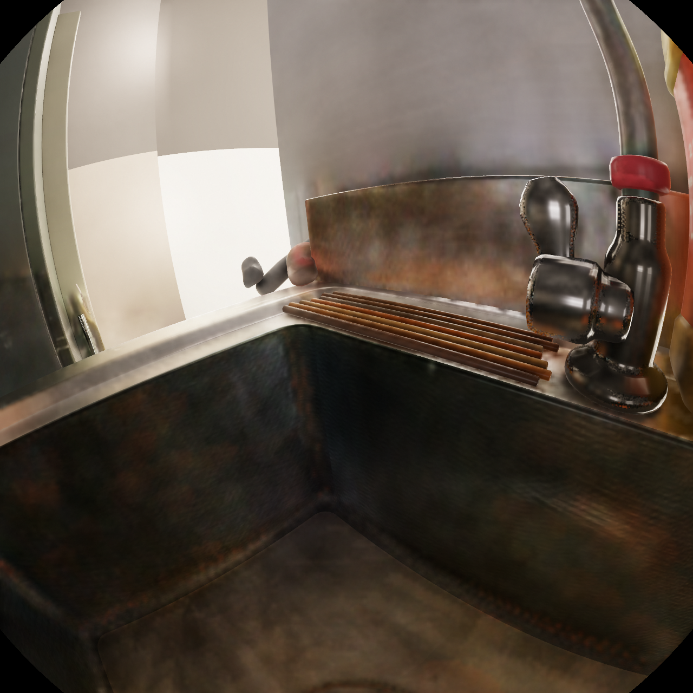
The z-distance from the camera to the grey rounded knob at x=253, y=265 is three hundred eight millimetres.
The dark tap handle at x=595, y=306 has a depth from the camera of eighty-nine millimetres.
The depth at the spot at x=176, y=329 is two hundred fourteen millimetres.
